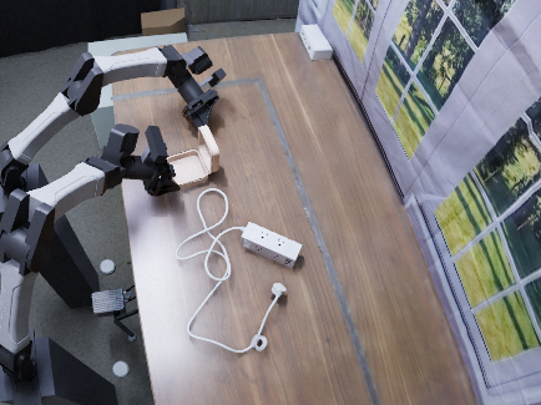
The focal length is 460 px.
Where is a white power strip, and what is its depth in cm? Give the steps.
Pixel: (263, 237)
Edge pixels: (243, 232), (297, 256)
Apparent span = √((297 - 243)² + (256 - 232)²) = 59 px
Physical span ≈ 14.0 cm
Distance from the camera = focal length × physical span / apparent span = 460 × 14.0 / 59 = 109.2 cm
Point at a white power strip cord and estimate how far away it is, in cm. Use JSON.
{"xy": [277, 287], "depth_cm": 104.2}
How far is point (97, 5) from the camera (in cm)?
248.7
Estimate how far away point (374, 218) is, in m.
1.192
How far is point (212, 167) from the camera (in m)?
1.171
